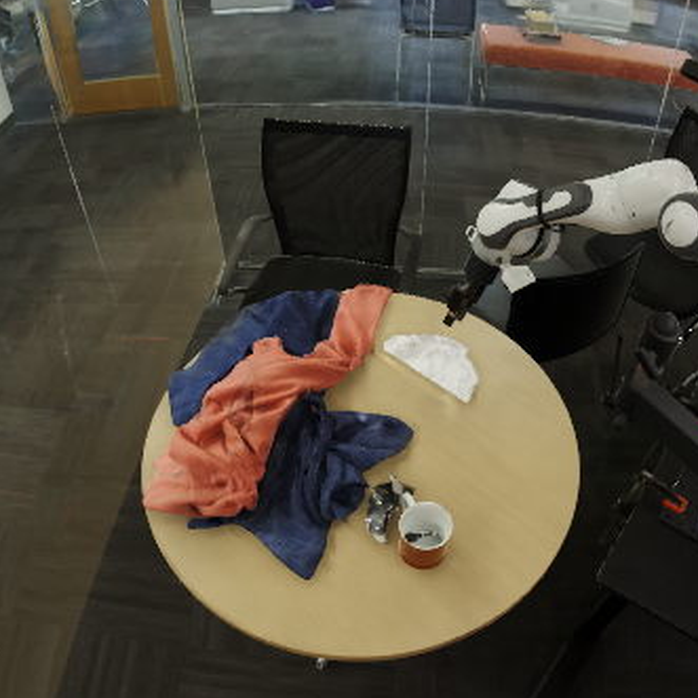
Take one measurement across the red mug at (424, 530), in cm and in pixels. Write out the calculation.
Real span ≈ 12.2 cm
Edges: (419, 569), (429, 502)
Span in pixels = √((429 − 419)² + (569 − 502)²) = 68 px
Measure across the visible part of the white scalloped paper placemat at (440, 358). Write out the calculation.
Real span ≈ 20.4 cm
Edges: (405, 335), (478, 383)
Span in pixels = √((478 − 405)² + (383 − 335)²) = 87 px
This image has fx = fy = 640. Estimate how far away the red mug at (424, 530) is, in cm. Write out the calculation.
Distance = focal length × real span / span in pixels = 640 × 12.2 / 68 = 114.8 cm
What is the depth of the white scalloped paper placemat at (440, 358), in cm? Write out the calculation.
Distance = focal length × real span / span in pixels = 640 × 20.4 / 87 = 150.1 cm
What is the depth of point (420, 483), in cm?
123.8
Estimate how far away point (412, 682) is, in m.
1.646
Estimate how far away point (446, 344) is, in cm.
144.8
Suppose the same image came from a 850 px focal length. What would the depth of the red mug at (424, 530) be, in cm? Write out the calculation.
Distance = focal length × real span / span in pixels = 850 × 12.2 / 68 = 152.5 cm
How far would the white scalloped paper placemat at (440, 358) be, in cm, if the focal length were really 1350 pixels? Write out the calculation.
Distance = focal length × real span / span in pixels = 1350 × 20.4 / 87 = 316.6 cm
